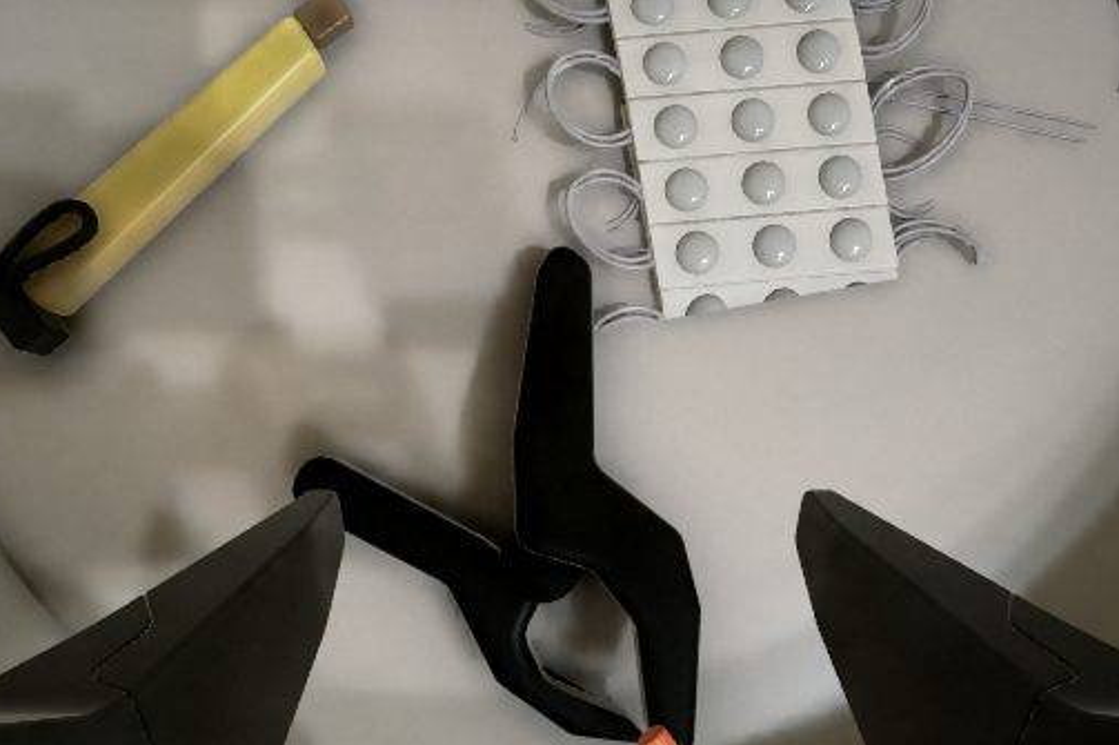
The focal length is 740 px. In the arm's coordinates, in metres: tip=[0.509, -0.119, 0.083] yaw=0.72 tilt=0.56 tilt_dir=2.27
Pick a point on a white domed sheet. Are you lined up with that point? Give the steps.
White domed sheet: at (717, 201)
Spot straight below the gripper: (559, 507)
Error right in the picture ≈ 0.052 m
Error up in the picture ≈ 0.097 m
Picture right, in the arm's axes = (cos(yaw), sin(yaw)) = (cos(0.72), sin(0.72)) = (0.752, 0.659)
Picture up, in the arm's axes = (-sin(yaw), cos(yaw)) = (-0.659, 0.752)
Move = error right * picture right + error up * picture up = 0.052 * (0.752, 0.659) + 0.097 * (-0.659, 0.752) = (-0.025, 0.107) m
Goal = tip + move = (0.509, -0.119) + (-0.025, 0.107) = (0.484, -0.012) m
Length of the move = sqrt((-0.025)^2 + 0.107^2) = 0.110 m
Lined up (within 0.02 m)? 0.110 >= 0.02, so no
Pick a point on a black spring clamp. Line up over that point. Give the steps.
Black spring clamp: at (559, 365)
Spot straight below the gripper: (559, 507)
Error right in the picture ≈ 0.001 m
Error up in the picture ≈ 0.040 m
Picture right, in the arm's axes = (cos(yaw), sin(yaw)) = (cos(0.72), sin(0.72)) = (0.752, 0.659)
Picture up, in the arm's axes = (-sin(yaw), cos(yaw)) = (-0.659, 0.752)
Move = error right * picture right + error up * picture up = 0.001 * (0.752, 0.659) + 0.040 * (-0.659, 0.752) = (-0.026, 0.031) m
Goal = tip + move = (0.509, -0.119) + (-0.026, 0.031) = (0.483, -0.088) m
Length of the move = sqrt((-0.026)^2 + 0.031^2) = 0.040 m
Lined up before the move (within 0.02 m)? 0.040 >= 0.02, so no
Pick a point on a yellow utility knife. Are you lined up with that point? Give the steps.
Yellow utility knife: at (38, 272)
Spot straight below the gripper: (559, 507)
Error right in the picture ≈ -0.158 m
Error up in the picture ≈ 0.072 m
Picture right, in the arm's axes = (cos(yaw), sin(yaw)) = (cos(0.72), sin(0.72)) = (0.752, 0.659)
Picture up, in the arm's axes = (-sin(yaw), cos(yaw)) = (-0.659, 0.752)
Move = error right * picture right + error up * picture up = -0.158 * (0.752, 0.659) + 0.072 * (-0.659, 0.752) = (-0.166, -0.050) m
Goal = tip + move = (0.509, -0.119) + (-0.166, -0.050) = (0.343, -0.169) m
Length of the move = sqrt((-0.166)^2 + (-0.050)^2) = 0.173 m
Lined up (within 0.02 m)? 0.173 >= 0.02, so no
